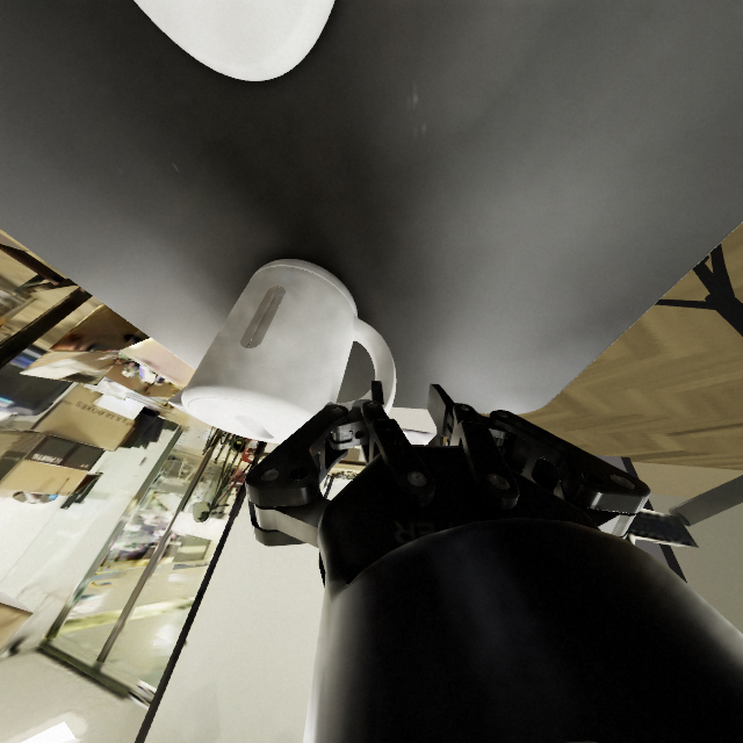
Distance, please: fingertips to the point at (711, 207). 25.0 cm
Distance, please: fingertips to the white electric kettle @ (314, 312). 11.0 cm
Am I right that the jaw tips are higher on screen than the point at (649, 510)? yes
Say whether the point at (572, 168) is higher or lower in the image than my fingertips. higher
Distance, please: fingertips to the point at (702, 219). 25.0 cm
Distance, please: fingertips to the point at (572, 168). 19.0 cm
